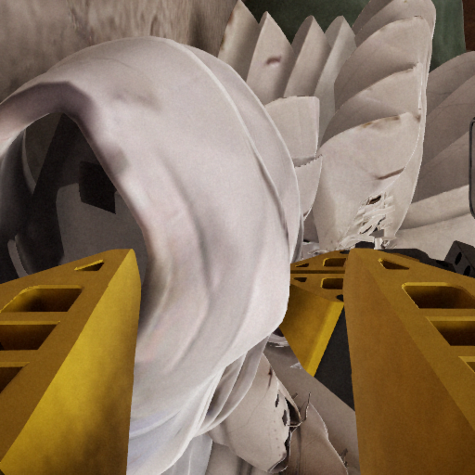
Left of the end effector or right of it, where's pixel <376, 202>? Pixel <376, 202>? right.
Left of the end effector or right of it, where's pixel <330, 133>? Pixel <330, 133>? right.
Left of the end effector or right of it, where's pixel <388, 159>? Pixel <388, 159>? right.
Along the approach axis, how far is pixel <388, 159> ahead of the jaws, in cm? About 26.4 cm.
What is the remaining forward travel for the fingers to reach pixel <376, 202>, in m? Looks like 0.298 m.
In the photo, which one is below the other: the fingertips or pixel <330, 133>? The fingertips appear below pixel <330, 133> in the photo.
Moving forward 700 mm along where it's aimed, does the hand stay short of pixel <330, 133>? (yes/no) No.
